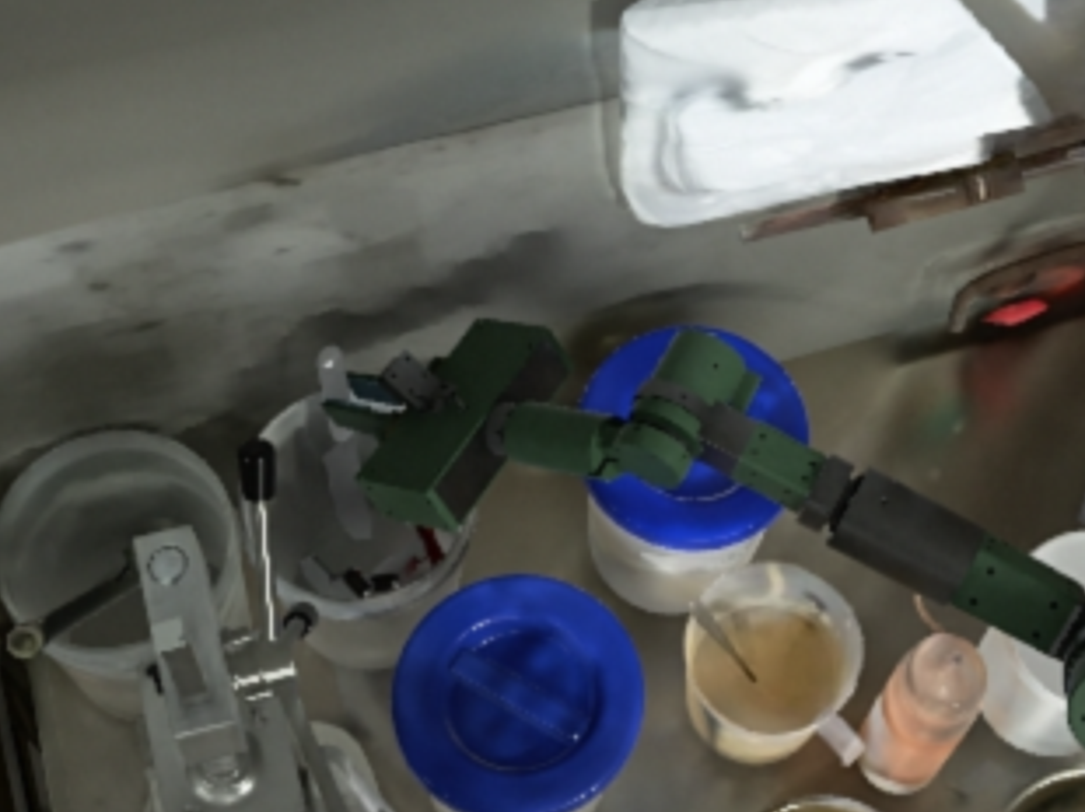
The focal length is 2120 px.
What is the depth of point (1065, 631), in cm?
137.8
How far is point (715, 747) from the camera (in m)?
1.742
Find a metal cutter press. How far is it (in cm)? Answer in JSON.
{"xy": [264, 747], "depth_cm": 136.9}
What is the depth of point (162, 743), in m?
1.362
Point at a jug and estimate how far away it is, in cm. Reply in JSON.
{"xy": [761, 610], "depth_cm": 174.3}
